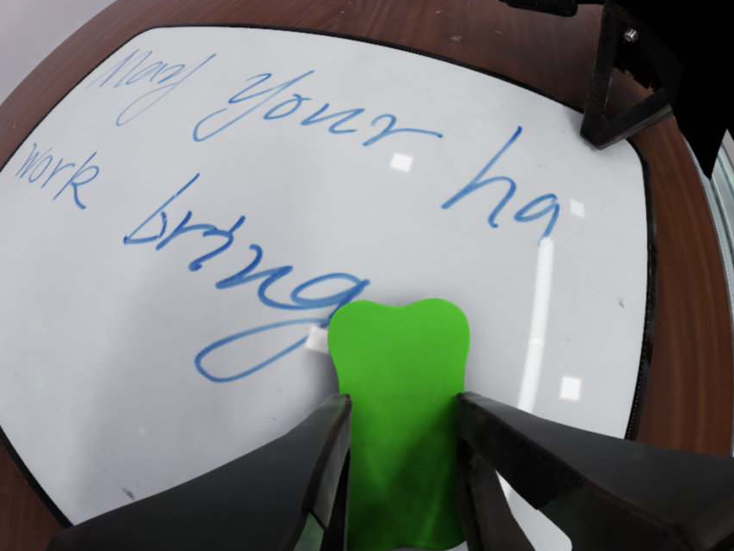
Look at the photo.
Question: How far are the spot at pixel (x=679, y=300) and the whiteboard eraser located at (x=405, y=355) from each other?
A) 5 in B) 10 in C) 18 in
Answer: A)

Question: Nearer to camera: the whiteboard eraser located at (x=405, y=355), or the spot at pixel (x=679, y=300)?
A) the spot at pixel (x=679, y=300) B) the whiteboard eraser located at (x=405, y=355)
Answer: B)

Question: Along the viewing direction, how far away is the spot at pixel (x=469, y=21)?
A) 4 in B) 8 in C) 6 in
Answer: B)

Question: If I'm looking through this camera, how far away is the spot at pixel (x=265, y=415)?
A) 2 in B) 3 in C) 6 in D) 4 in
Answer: D)

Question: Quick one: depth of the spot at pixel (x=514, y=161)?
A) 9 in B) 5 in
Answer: B)

